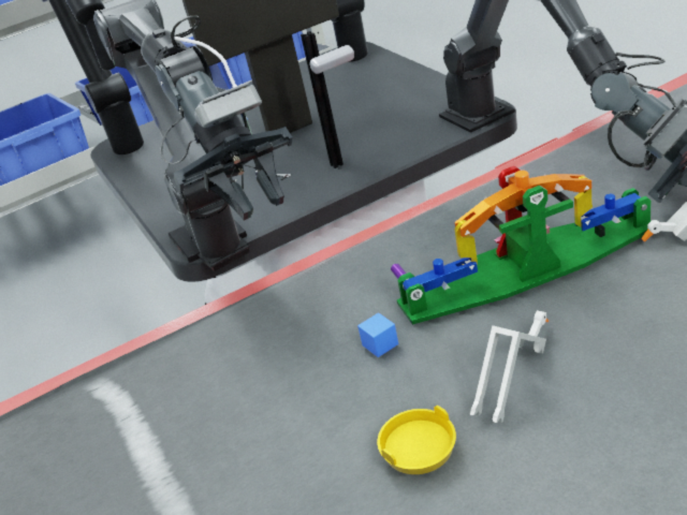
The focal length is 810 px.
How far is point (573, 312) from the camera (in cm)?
105.6
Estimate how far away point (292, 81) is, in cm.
167.9
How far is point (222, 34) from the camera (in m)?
1.536
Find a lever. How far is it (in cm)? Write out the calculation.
Location: (453, 268)
Endpoints: (413, 277), (477, 270)
Apparent size = sqrt((477 - 413)**2 + (277 - 270)**2) = 64 px
Actual size ~ 8.8 cm
Depth = focal length * actual size / apparent size = 810 * 8.8 / 64 = 111.4 cm
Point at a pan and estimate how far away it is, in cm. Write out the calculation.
Location: (434, 433)
Endpoints: (383, 457), (452, 425)
Apparent size = sqrt((452 - 383)**2 + (457 - 425)**2) = 76 px
Actual size ~ 8.8 cm
Depth = focal length * actual size / apparent size = 810 * 8.8 / 76 = 93.8 cm
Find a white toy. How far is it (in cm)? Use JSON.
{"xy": [674, 223], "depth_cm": 112.9}
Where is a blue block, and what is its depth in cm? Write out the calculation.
Location: (375, 330)
Endpoints: (368, 318), (388, 350)
Apparent size = sqrt((388 - 368)**2 + (350 - 318)**2) = 38 px
Actual size ~ 4.9 cm
Depth = focal length * actual size / apparent size = 810 * 4.9 / 38 = 104.4 cm
